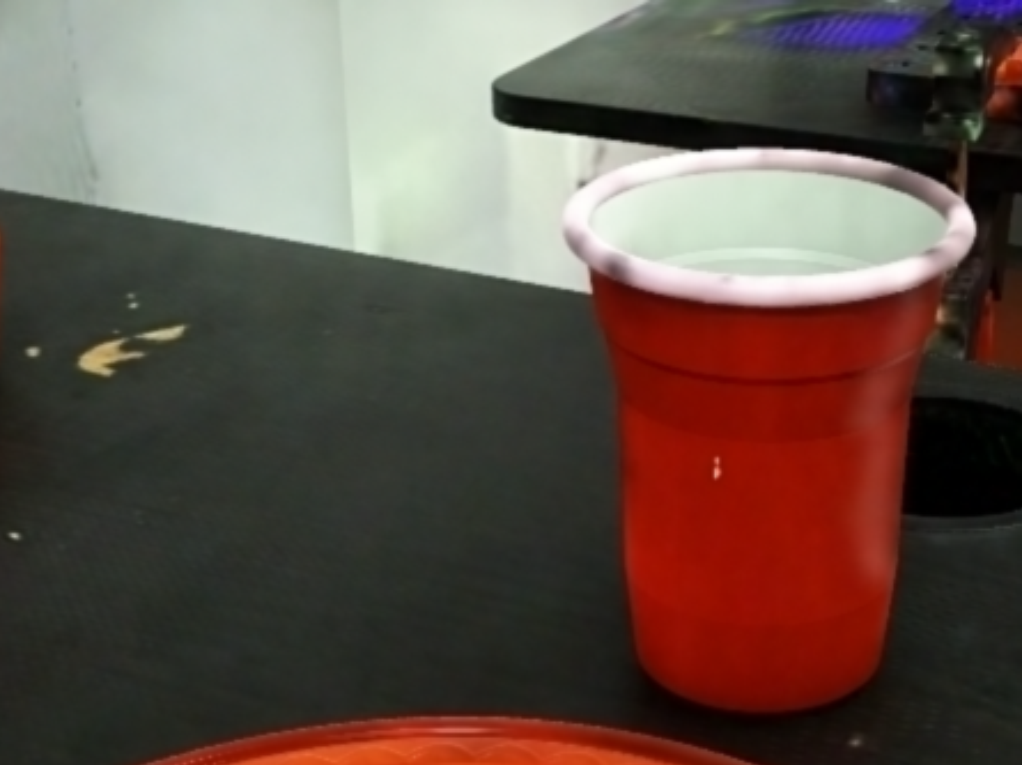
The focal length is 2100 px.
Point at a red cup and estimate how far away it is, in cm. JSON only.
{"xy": [747, 292], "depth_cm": 37.4}
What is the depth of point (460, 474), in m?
0.534
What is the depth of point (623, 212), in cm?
43.0
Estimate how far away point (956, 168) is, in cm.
71.8
